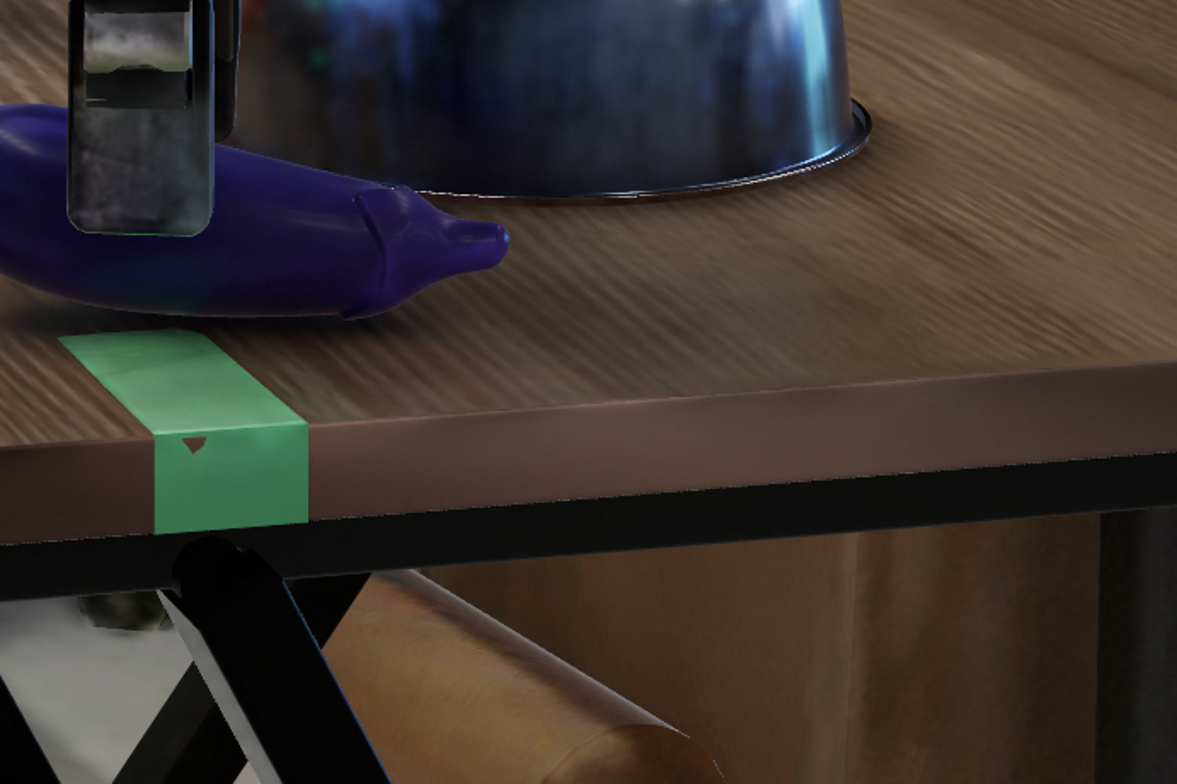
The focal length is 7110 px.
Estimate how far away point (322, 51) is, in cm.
122.2
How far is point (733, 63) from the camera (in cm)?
121.8
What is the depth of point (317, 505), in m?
1.072
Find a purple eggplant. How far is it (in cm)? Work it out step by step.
Pixel: (331, 254)
Endpoints: (199, 316), (238, 148)
Apparent size = √((238 - 199)² + (316 - 148)²) = 172 px
True size ≈ 2.7 cm
Distance from the camera = focal length × true size / apparent size = 7110 × 2.7 / 172 = 111.6 cm
